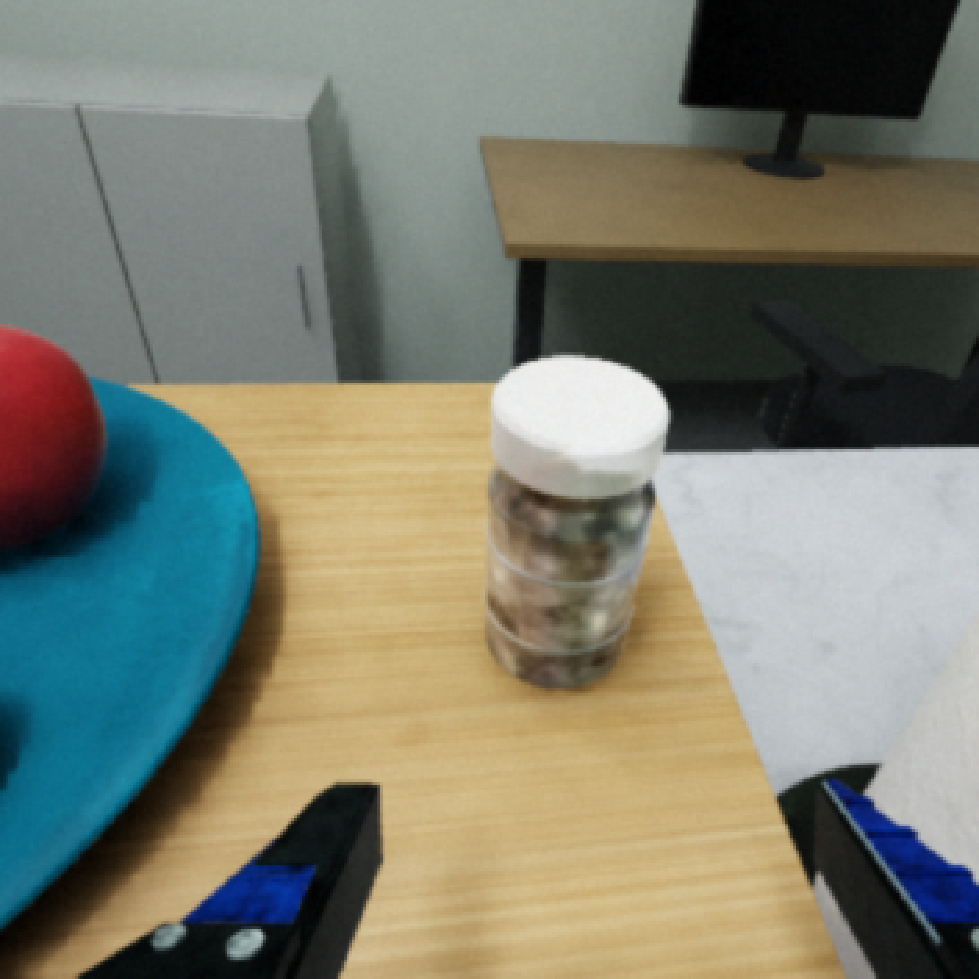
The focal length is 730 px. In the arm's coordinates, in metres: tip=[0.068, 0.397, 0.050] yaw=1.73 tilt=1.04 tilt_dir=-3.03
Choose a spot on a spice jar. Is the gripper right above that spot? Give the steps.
Spice jar: at (550, 639)
Where the gripper would land: (563, 955)
Offset right in the image ≈ -0.005 m
Offset up in the image ≈ 0.067 m
Image right, in the arm's axes = (cos(yaw), sin(yaw)) = (cos(1.73), sin(1.73)) = (-0.159, 0.987)
Image up, in the arm's axes = (-sin(yaw), cos(yaw)) = (-0.987, -0.159)
Move = offset right * image right + offset up * image up = -0.005 * (-0.159, 0.987) + 0.067 * (-0.987, -0.159) = (-0.065, -0.016) m
Goal = tip + move = (0.068, 0.397) + (-0.065, -0.016) = (0.003, 0.381) m
Distance to move = sqrt((-0.065)^2 + (-0.016)^2) = 0.067 m
Lined up (within 0.02 m)? 0.067 >= 0.02, so no
